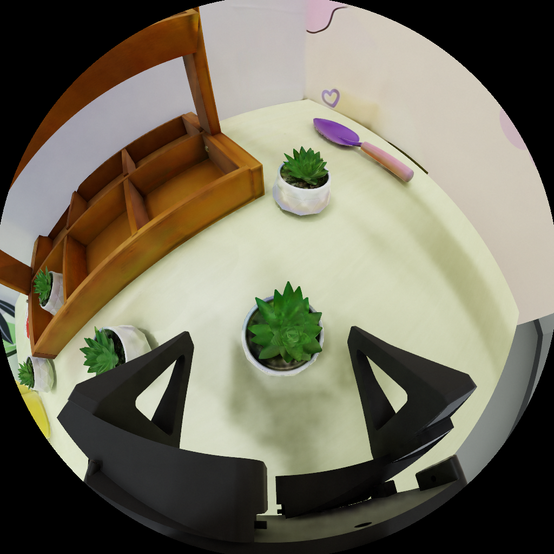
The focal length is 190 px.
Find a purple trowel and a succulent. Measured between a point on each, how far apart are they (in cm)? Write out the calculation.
Purple trowel: at (337, 132), depth ≈ 27.6 cm
Succulent: at (279, 324), depth ≈ 11.7 cm
Gap in the image plane ≈ 31.4 cm
Depth gap = 27.6 − 11.7 = 15.9 cm
Straight-line distance = √(gap in the image plane² + depth gap²) = √(31.4² + 15.9²) = 35.2 cm
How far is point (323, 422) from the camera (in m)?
0.136
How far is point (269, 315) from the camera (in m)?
0.123
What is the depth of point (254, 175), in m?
0.183
